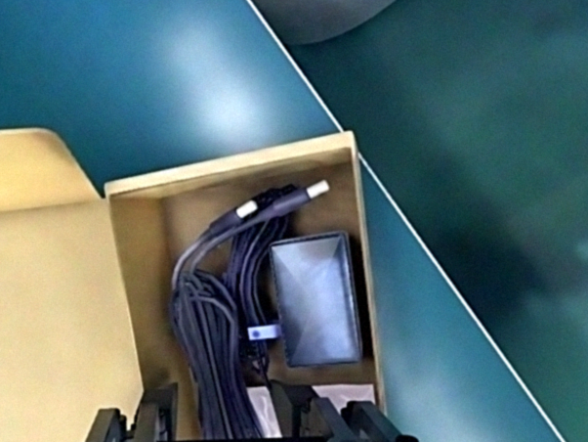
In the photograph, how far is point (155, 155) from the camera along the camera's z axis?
0.247m

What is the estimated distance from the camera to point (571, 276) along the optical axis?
3.022ft

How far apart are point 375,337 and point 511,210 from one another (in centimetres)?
82.8

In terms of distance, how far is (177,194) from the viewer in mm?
240

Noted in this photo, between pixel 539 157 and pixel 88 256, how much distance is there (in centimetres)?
89.2

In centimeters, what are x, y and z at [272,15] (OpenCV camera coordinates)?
(-4.6, -29.7, 78.3)

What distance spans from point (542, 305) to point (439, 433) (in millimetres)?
787

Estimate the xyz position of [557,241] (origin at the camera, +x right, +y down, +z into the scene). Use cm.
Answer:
(43.6, 5.0, 92.4)

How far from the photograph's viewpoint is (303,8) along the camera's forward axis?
2.517 ft

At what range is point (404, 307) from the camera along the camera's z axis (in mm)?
231

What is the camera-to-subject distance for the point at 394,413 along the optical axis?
9.13 inches

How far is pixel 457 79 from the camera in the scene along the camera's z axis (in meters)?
0.944

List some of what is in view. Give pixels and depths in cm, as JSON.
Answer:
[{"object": "power adapter", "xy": [311, 266], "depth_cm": 20.8}]

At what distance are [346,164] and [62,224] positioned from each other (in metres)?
0.127

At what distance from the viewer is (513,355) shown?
3.064ft
